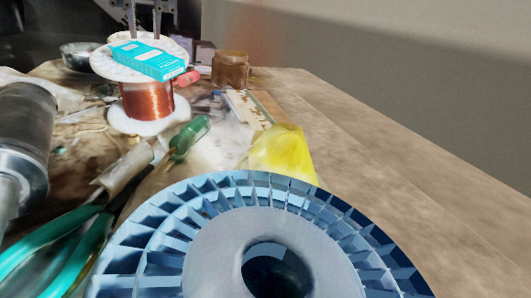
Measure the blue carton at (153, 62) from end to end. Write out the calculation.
Real span ≈ 10.3 cm
Opposite edges: (109, 44), (180, 74)
Span in pixels = √((180 - 109)² + (74 - 44)²) = 77 px
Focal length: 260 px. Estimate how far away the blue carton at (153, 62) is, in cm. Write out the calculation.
Depth = focal length · real span / span in pixels = 260 · 10.3 / 77 = 34.8 cm
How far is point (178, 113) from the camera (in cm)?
40.9
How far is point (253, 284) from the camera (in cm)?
10.4
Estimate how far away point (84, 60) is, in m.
0.54
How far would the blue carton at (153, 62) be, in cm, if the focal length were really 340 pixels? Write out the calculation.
Depth = focal length · real span / span in pixels = 340 · 10.3 / 77 = 45.5 cm
